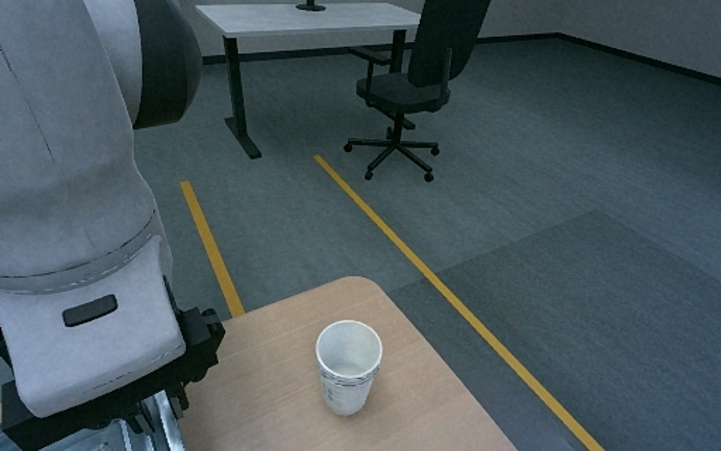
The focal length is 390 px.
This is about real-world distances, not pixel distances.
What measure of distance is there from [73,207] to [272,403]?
0.379 m

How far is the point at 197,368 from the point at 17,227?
110 mm

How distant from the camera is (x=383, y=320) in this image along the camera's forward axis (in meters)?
0.587

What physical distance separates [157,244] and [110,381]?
0.231 ft

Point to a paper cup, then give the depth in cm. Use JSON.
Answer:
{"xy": [345, 405], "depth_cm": 45.0}

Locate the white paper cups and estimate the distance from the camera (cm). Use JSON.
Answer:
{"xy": [341, 355], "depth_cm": 48.8}

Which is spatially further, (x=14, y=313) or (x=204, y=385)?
(x=204, y=385)

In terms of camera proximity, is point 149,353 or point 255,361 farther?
point 255,361

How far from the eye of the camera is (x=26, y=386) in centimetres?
15.9

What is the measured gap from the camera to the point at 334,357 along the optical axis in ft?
1.588

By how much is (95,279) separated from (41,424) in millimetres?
68

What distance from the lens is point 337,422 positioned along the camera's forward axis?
1.521 ft

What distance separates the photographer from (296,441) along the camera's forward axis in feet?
1.453

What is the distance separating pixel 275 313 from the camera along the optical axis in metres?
0.583

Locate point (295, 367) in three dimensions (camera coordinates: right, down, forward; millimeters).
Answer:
(-87, 188, 516)

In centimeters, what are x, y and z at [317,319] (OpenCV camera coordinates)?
(-6.4, 14.0, 58.0)

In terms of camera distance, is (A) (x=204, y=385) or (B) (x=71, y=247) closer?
(B) (x=71, y=247)

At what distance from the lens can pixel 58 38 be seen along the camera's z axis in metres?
0.144

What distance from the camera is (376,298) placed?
0.622m
